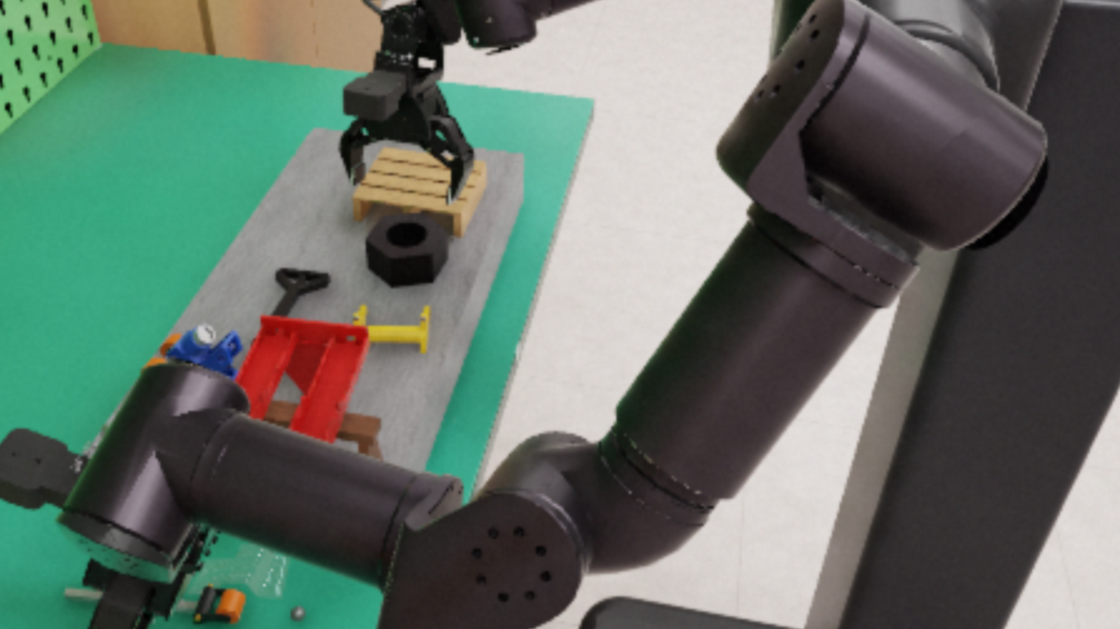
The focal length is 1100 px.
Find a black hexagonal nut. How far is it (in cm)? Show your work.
Position in the image: (407, 264)
Endpoints: (366, 250), (447, 250)
Apparent size = 447 − 366 = 81 px
True size ≈ 9.6 cm
Distance = focal length × true size / apparent size = 1100 × 9.6 / 81 = 130.4 cm
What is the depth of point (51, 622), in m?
1.02
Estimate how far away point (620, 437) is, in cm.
62.1
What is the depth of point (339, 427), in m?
0.99
